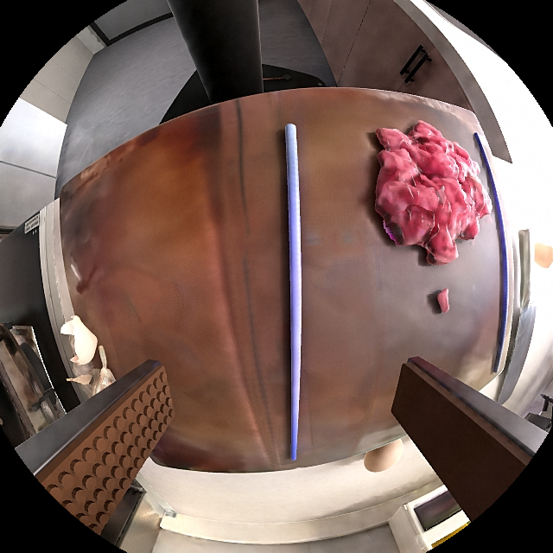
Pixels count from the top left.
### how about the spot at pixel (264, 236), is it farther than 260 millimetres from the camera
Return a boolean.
false

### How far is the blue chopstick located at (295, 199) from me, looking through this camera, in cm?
approximately 12.1 centimetres

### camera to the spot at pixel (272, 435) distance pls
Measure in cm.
approximately 14.3 centimetres

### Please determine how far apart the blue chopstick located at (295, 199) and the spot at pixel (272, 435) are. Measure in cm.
approximately 17.6 centimetres

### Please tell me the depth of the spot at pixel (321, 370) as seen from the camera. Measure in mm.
approximately 138 millimetres

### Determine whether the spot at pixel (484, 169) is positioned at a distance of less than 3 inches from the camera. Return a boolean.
false

